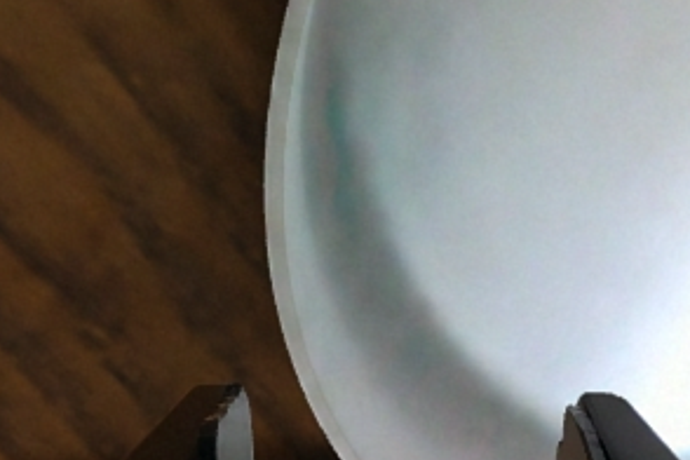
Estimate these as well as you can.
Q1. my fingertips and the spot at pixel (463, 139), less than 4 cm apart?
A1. no

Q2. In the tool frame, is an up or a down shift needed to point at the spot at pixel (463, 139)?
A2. down

